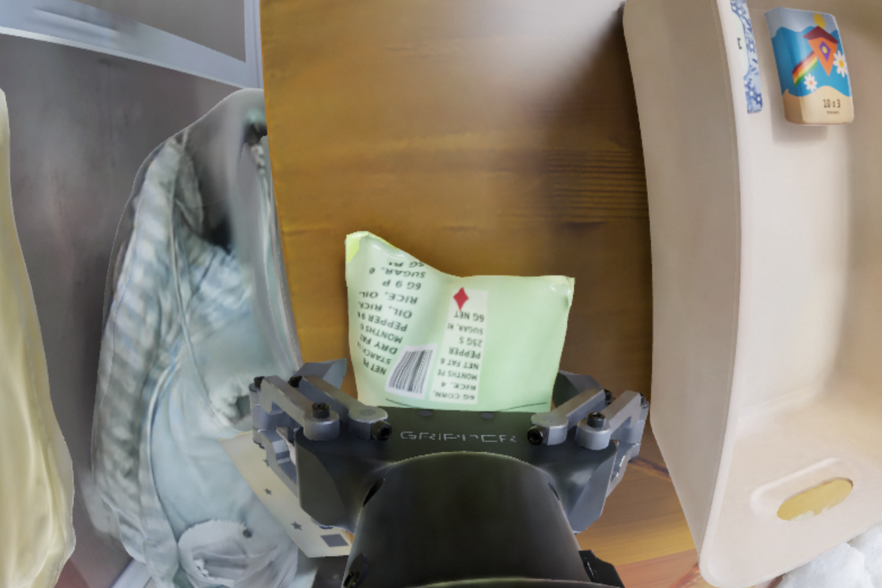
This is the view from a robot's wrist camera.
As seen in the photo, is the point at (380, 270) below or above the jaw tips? above
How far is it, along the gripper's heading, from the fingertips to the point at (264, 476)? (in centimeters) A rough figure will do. 9 centimeters
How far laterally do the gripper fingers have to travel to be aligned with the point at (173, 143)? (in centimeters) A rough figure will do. 27 centimeters to the left
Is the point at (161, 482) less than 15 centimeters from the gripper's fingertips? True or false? false
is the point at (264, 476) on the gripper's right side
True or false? false
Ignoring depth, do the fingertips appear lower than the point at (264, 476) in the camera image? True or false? false
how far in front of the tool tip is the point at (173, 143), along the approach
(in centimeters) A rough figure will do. 17 centimeters
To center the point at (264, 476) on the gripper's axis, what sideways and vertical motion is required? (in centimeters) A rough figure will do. 15 centimeters to the left, 14 centimeters down
